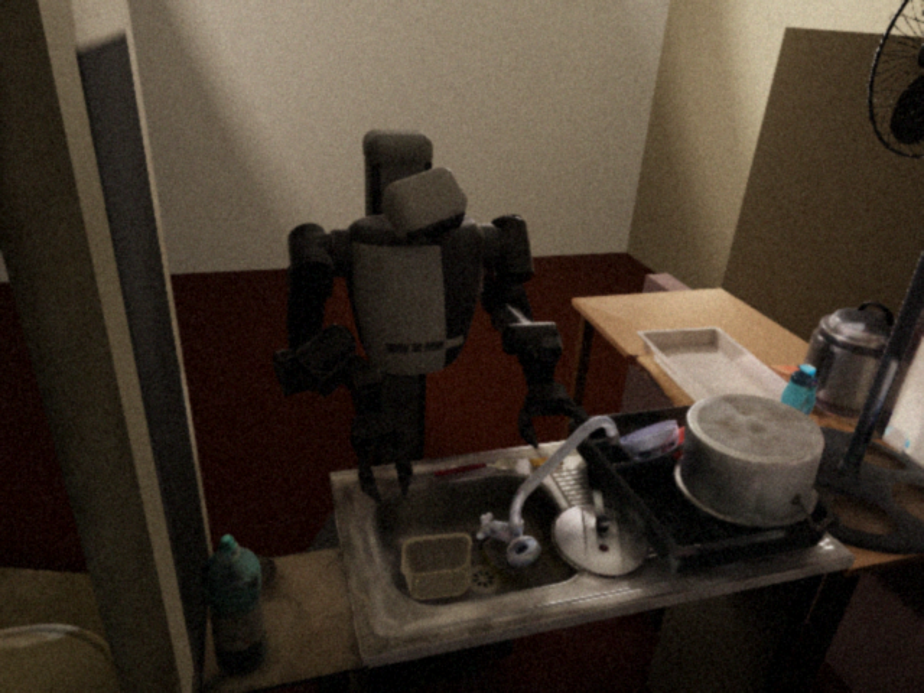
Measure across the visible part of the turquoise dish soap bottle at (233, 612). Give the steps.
Physical size ≈ 7.5 cm
Edge pixels: (211, 615), (262, 610)
Size in pixels = √((262 − 211)² + (615 − 610)²) = 51 px
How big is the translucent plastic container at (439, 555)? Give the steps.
Physical size ≈ 13.1 cm
Edge pixels: (436, 535), (436, 597)
Size in pixels = 597 − 535 = 62 px
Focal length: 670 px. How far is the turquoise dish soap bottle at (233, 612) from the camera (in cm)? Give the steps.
Depth = focal length × physical size / size in pixels = 670 × 7.5 / 51 = 98.5 cm
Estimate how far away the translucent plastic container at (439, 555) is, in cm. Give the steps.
Depth = focal length × physical size / size in pixels = 670 × 13.1 / 62 = 141.6 cm
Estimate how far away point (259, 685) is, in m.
1.062
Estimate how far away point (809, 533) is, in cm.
134.0
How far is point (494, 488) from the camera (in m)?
1.565
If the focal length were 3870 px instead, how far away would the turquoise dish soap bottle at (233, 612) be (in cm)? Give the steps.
Depth = focal length × physical size / size in pixels = 3870 × 7.5 / 51 = 569.1 cm
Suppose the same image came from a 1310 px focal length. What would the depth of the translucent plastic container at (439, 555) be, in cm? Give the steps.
Depth = focal length × physical size / size in pixels = 1310 × 13.1 / 62 = 276.8 cm
